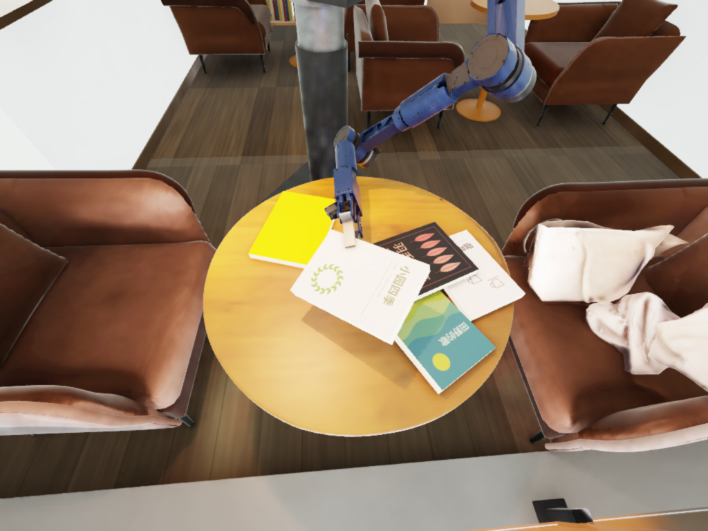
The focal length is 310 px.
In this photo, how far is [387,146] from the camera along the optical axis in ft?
7.712

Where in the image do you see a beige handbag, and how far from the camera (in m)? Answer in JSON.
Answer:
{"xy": [551, 267], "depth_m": 1.031}

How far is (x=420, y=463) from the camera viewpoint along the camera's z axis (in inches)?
38.90

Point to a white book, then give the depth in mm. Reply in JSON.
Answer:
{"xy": [372, 274], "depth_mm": 561}

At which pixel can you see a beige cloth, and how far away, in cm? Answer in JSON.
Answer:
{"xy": [641, 323], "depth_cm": 92.8}

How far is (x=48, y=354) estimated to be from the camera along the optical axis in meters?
0.927

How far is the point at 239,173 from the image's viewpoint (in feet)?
6.982

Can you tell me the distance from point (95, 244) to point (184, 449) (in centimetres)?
84.0

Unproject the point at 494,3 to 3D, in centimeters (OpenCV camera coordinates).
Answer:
(26.5, -49.4, 58.6)

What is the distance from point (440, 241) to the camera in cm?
74.0

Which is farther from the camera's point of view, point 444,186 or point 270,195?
point 444,186

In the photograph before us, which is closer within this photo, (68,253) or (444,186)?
(68,253)

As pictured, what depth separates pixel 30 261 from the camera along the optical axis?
999 millimetres

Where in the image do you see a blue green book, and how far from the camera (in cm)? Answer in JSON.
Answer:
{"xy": [426, 325], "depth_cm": 62.3}

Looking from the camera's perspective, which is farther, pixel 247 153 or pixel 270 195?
pixel 247 153

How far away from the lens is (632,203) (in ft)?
3.559

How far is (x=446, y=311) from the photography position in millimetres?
647

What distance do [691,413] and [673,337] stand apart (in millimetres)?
197

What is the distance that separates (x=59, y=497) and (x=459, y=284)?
1.299 m

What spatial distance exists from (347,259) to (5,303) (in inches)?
42.21

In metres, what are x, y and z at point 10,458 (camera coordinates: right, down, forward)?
(-1.234, 0.693, 1.117)
